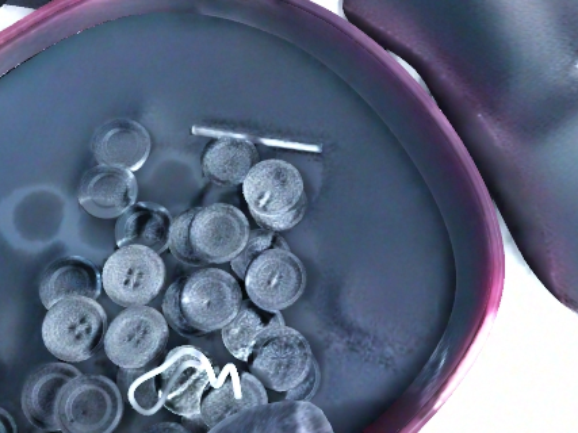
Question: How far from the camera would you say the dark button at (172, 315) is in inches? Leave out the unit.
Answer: 10.8

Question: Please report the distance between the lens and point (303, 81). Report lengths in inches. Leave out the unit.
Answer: 12.5

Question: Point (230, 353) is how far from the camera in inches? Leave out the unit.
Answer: 10.8

